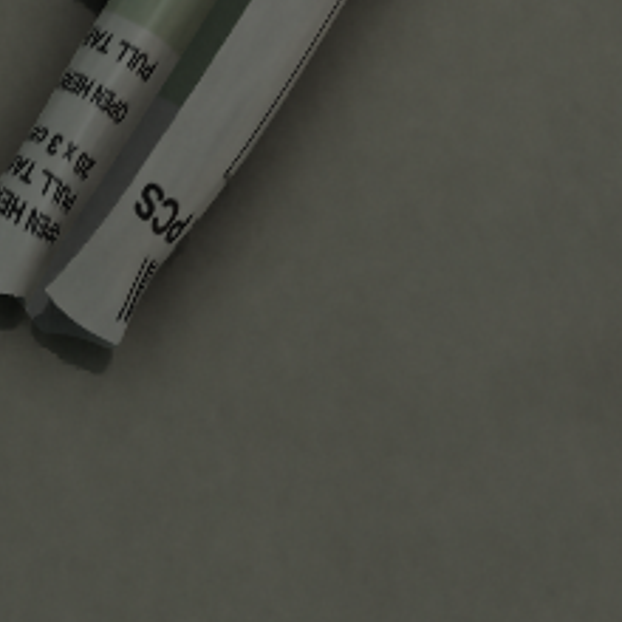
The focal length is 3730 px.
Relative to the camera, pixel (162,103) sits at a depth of 471 millimeters.
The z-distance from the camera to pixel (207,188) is 460 millimeters.
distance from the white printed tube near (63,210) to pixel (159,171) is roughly 13 millimeters
